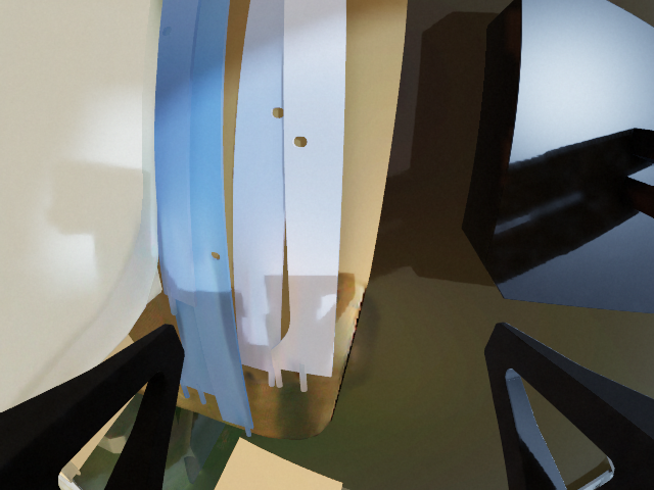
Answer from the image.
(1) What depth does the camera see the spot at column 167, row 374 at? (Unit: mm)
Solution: 79 mm
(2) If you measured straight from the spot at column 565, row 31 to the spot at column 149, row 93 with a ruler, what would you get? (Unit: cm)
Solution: 59.0 cm
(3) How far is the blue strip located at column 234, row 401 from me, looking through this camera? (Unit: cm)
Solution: 21.9 cm
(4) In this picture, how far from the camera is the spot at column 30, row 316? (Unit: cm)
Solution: 7.2 cm
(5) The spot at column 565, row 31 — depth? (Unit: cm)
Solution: 32.3 cm
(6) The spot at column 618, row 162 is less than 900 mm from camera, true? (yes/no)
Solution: yes
